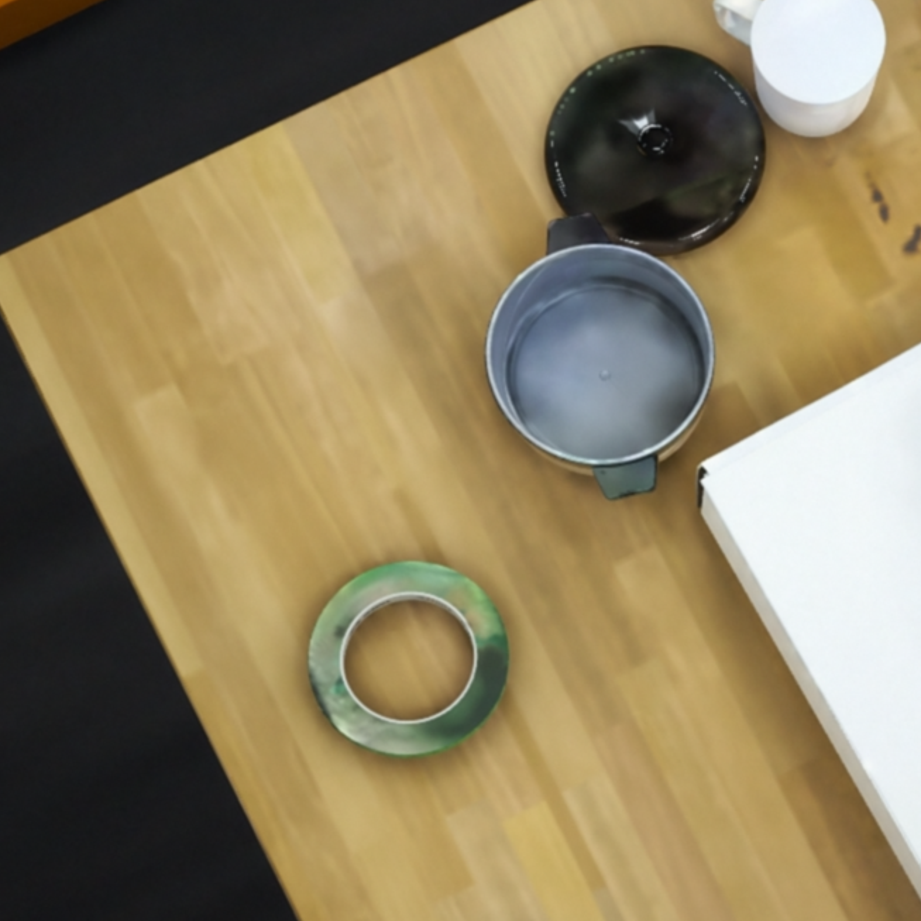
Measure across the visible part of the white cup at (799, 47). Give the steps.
Actual size ≈ 7.5 cm
Opposite edges: (754, 72), (876, 7)
Apparent size = √((876 - 754)² + (72 - 7)²) = 138 px
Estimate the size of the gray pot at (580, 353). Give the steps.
Actual size ≈ 12.8 cm
Opposite edges: (503, 292), (698, 421)
Apparent size = √((698 - 503)² + (421 - 292)²) = 234 px
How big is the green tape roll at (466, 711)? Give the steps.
Actual size ≈ 10.9 cm
Opposite edges: (307, 659), (508, 659)
Apparent size = 508 - 307 = 201 px
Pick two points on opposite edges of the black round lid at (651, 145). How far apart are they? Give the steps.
Actual size ≈ 12.3 cm
Opposite edges: (558, 99), (754, 197)
Apparent size = √((754 - 558)² + (197 - 99)²) = 219 px
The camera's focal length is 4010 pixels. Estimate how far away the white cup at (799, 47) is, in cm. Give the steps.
Distance = focal length × actual size / apparent size = 4010 × 7.5 / 138 = 217.9 cm
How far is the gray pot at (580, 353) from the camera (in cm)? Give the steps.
Distance = focal length × actual size / apparent size = 4010 × 12.8 / 234 = 219.4 cm
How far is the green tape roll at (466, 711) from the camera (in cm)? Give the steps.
Distance = focal length × actual size / apparent size = 4010 × 10.9 / 201 = 217.5 cm
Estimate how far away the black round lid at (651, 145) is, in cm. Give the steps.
Distance = focal length × actual size / apparent size = 4010 × 12.3 / 219 = 225.2 cm
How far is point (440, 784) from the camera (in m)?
2.182
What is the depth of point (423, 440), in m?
2.220
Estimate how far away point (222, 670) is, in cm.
219.5
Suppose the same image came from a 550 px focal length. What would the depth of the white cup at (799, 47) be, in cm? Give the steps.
Distance = focal length × actual size / apparent size = 550 × 7.5 / 138 = 29.9 cm
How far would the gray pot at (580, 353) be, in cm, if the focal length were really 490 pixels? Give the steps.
Distance = focal length × actual size / apparent size = 490 × 12.8 / 234 = 26.8 cm
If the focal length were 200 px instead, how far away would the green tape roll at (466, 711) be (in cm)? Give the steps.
Distance = focal length × actual size / apparent size = 200 × 10.9 / 201 = 10.8 cm
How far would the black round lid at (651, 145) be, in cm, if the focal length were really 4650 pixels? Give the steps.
Distance = focal length × actual size / apparent size = 4650 × 12.3 / 219 = 261.2 cm
